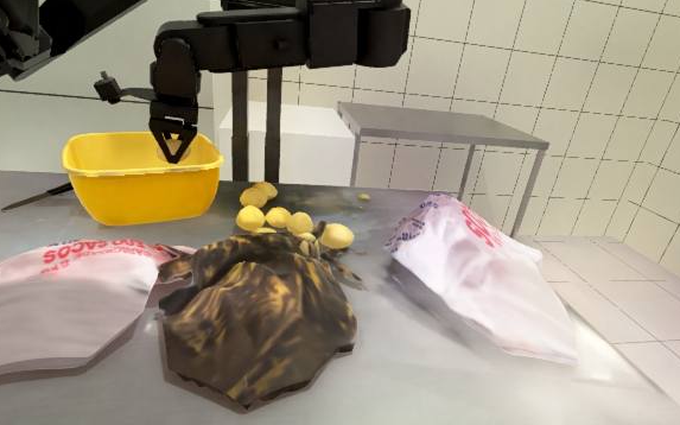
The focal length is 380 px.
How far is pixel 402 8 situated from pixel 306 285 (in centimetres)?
45.3

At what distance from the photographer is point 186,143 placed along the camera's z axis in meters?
0.61

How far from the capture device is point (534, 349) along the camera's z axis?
15.05 inches

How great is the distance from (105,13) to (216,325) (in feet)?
2.62

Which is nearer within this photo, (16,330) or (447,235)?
(16,330)

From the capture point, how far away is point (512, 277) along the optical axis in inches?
17.40

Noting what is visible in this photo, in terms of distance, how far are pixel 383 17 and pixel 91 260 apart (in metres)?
0.51

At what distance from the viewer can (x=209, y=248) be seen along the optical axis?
0.45 m

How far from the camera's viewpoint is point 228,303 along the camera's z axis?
378mm

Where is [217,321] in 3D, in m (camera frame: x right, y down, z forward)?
(-0.119, 0.106, 0.370)

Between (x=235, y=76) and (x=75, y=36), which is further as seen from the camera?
(x=235, y=76)

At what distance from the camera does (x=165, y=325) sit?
14.82 inches

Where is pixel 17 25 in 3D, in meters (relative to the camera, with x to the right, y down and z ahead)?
(-0.489, -0.283, 0.590)

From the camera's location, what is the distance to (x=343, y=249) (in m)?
0.56

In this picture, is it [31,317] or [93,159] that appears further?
[93,159]

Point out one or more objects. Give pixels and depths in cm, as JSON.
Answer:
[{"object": "yellow potato", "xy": [252, 196], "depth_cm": 64.8}, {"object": "white printed shopping bag", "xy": [525, 306], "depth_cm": 41.5}, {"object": "yellow plastic bowl", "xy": [112, 176], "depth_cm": 50.8}, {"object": "black handled knife", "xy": [68, 186], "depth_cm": 65.4}]

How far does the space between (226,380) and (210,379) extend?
0.01 metres

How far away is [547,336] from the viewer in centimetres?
39.5
